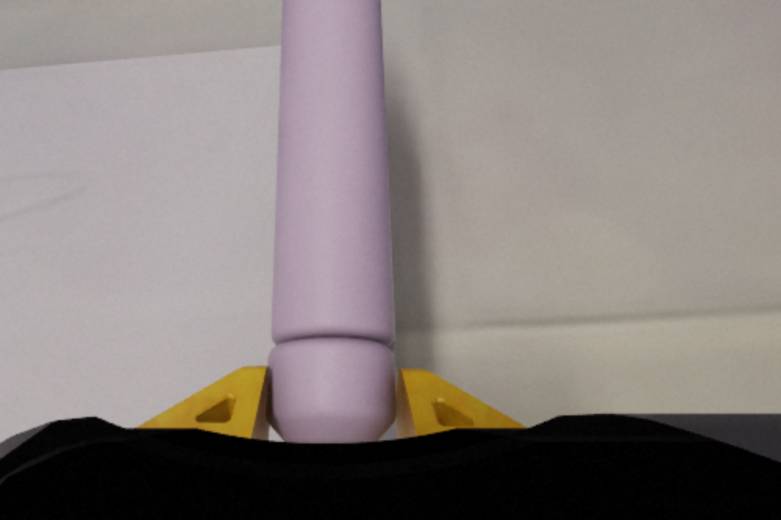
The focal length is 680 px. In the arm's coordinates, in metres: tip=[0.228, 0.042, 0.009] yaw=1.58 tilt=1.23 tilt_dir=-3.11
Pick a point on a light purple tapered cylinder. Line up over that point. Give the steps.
Light purple tapered cylinder: pixel (322, 241)
Where the gripper would land: (332, 391)
Gap right in the image ≈ -0.001 m
Gap up in the image ≈ 0.021 m
Image right, in the arm's axes = (cos(yaw), sin(yaw)) = (cos(1.58), sin(1.58)) = (-0.009, 1.000)
Image up, in the arm's axes = (-sin(yaw), cos(yaw)) = (-1.000, -0.009)
Move = gap right · image right + gap up · image up = -0.001 · (-0.009, 1.000) + 0.021 · (-1.000, -0.009) = (-0.021, -0.001) m
New position = tip + move = (0.228, 0.042) + (-0.021, -0.001) = (0.207, 0.041) m
Distance to move = √((-0.021)² + (-0.001)²) = 0.021 m
Lined up already (within 0.02 m)? 0.021 ≥ 0.02, so no
